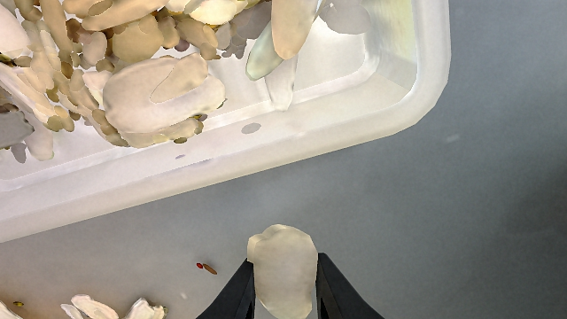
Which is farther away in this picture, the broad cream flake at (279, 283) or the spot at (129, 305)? The spot at (129, 305).
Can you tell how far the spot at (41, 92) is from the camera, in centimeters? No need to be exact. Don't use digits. Twelve centimetres.
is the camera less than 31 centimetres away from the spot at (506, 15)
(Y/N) Y.
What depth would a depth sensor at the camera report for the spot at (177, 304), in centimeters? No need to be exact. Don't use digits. Twenty-one centimetres.
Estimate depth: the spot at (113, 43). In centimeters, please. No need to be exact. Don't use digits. Eleven centimetres.
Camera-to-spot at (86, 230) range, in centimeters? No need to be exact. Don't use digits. Nineteen centimetres.
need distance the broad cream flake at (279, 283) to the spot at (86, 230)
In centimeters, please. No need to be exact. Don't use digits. Fifteen centimetres.
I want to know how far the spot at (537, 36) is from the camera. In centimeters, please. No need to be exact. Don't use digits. Thirteen centimetres.
